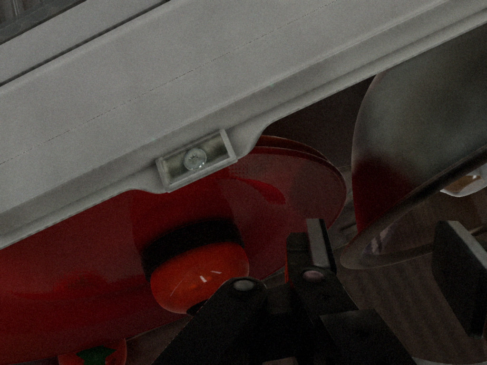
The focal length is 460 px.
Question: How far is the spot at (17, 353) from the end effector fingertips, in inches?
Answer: 10.3 in

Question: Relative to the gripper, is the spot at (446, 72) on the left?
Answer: No

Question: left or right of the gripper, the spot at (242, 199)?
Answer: Left

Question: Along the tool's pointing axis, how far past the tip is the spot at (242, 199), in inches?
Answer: 4.2 in

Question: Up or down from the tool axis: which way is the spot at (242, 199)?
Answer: Down

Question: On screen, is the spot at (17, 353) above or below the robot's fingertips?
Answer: Below

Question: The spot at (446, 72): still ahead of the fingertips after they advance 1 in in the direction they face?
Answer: No

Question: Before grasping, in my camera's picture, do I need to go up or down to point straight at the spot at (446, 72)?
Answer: Up

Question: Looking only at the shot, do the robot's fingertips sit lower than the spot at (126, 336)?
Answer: No

